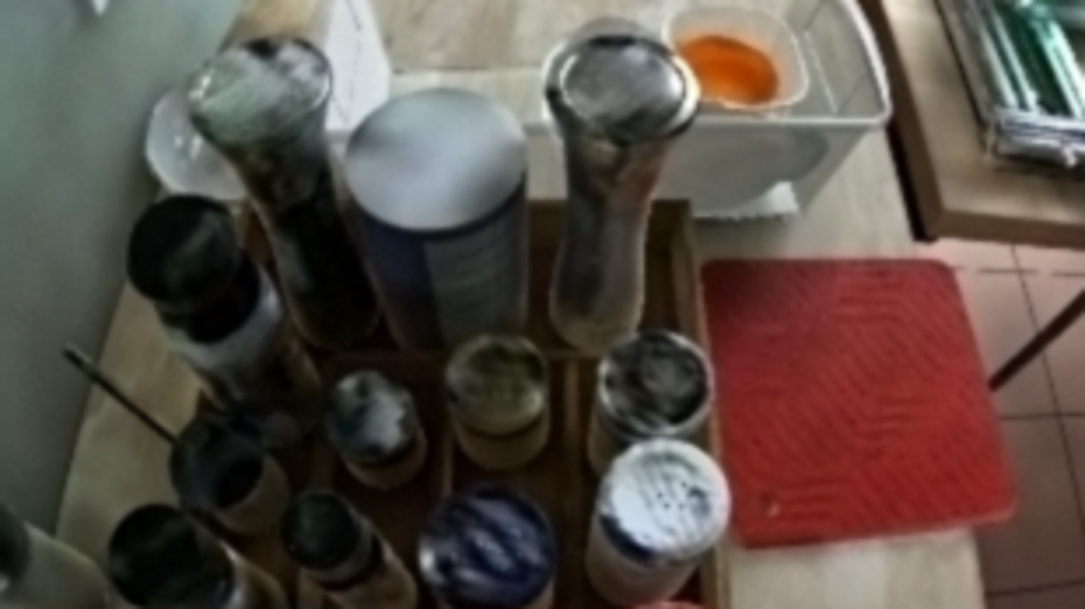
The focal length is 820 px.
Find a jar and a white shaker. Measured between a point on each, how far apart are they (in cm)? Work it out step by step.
Jar: pixel (323, 540), depth: about 26.1 cm
White shaker: pixel (631, 582), depth: about 34.8 cm
Offset in the image plane: about 11.5 cm
Depth offset = 34.8 - 26.1 = 8.7 cm
Straight-line distance = sqrt(offset in the image plane^2 + depth offset^2) = sqrt(11.5^2 + 8.7^2) = 14.4 cm
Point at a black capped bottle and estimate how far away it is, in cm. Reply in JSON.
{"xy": [281, 390], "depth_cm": 37.0}
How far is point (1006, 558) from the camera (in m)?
1.35
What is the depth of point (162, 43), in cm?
50.2
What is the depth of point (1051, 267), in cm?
173.3
